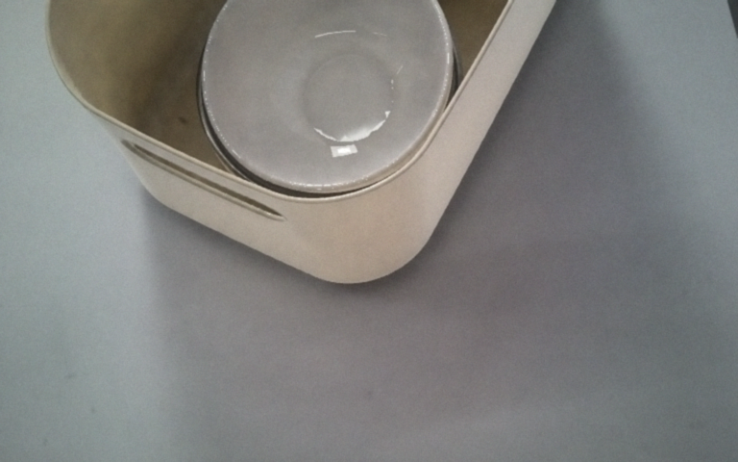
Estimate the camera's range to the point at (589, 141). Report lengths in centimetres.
Approximately 99.0 cm
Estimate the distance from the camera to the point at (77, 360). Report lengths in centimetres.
Approximately 97.5 cm
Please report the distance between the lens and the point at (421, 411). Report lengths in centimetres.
Approximately 95.4 cm
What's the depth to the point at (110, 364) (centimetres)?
Approximately 97.3 cm
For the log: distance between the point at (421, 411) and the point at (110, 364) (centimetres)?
Approximately 14.6 cm
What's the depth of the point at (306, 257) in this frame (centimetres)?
Approximately 93.6 cm
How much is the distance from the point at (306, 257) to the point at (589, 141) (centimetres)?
Approximately 15.3 cm
